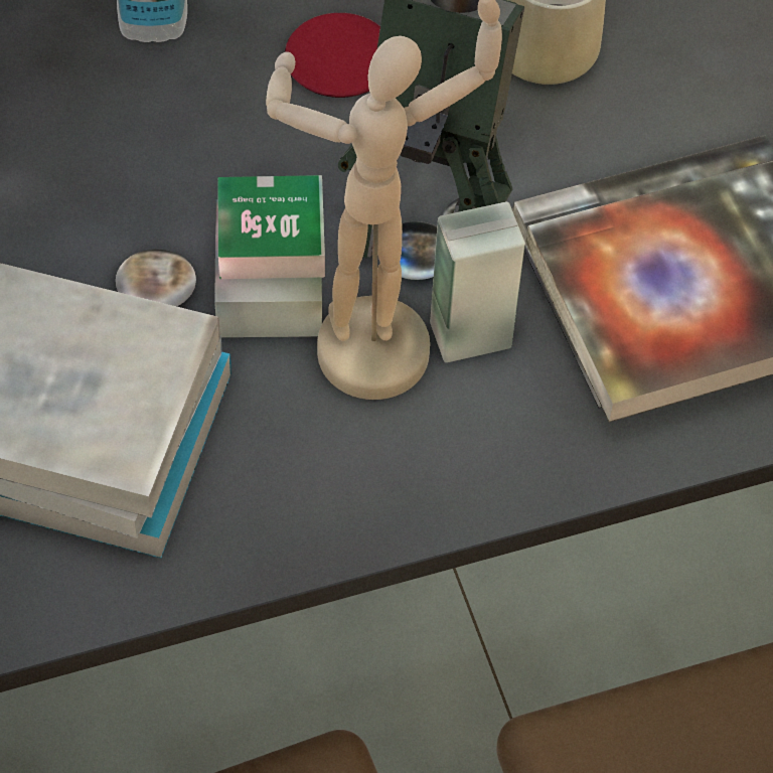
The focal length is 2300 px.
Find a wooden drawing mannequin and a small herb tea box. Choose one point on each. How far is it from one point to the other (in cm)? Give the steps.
Wooden drawing mannequin: pixel (360, 341), depth ≈ 169.3 cm
Small herb tea box: pixel (259, 221), depth ≈ 167.9 cm
Difference in the image plane ≈ 11.4 cm
Depth difference = 169.3 − 167.9 = 1.4 cm
Distance = √(difference in the image plane² + depth difference²) = √(11.4² + 1.4²) = 11.5 cm
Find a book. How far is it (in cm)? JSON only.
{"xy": [706, 289], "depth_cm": 168.4}
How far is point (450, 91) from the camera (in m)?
1.480
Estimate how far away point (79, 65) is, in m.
1.852
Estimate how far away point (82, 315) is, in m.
1.622
